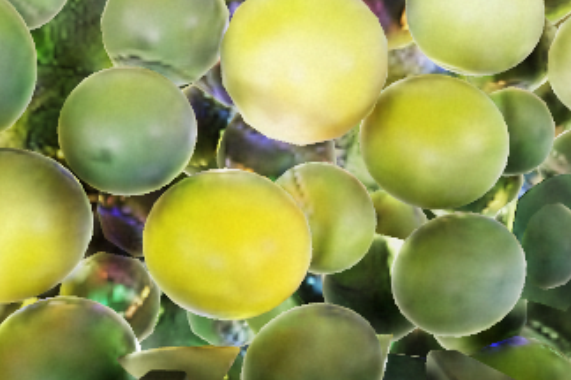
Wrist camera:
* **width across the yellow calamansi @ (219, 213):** 2 centimetres.
